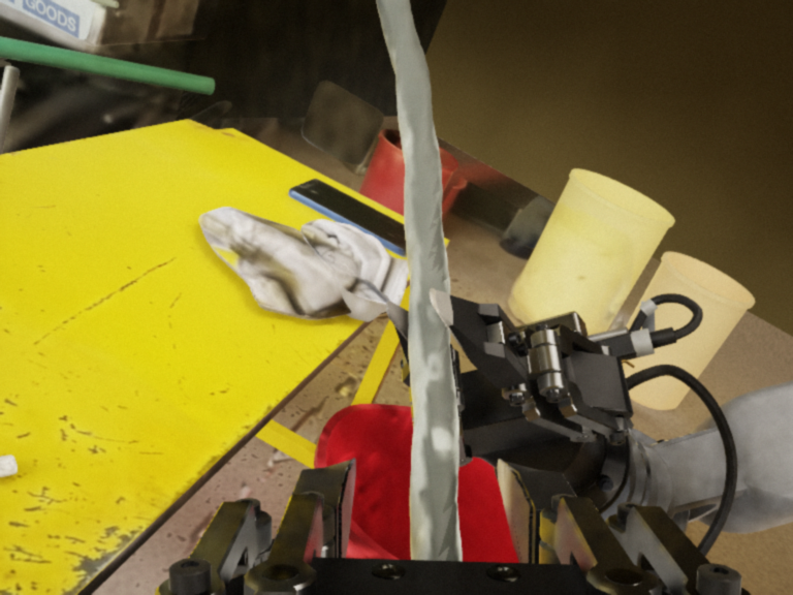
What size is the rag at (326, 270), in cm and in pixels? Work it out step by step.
Real size: about 17.1 cm
Endpoints: (218, 256), (406, 281)
Apparent size = sqrt((406 - 218)^2 + (281 - 256)^2) = 190 px
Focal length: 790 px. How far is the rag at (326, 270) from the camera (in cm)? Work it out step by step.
Distance = focal length * real size / apparent size = 790 * 17.1 / 190 = 71.1 cm
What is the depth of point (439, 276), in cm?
25.7
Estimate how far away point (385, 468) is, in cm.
112.2
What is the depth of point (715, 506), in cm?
47.5
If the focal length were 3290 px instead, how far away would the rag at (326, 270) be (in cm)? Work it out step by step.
Distance = focal length * real size / apparent size = 3290 * 17.1 / 190 = 296.1 cm
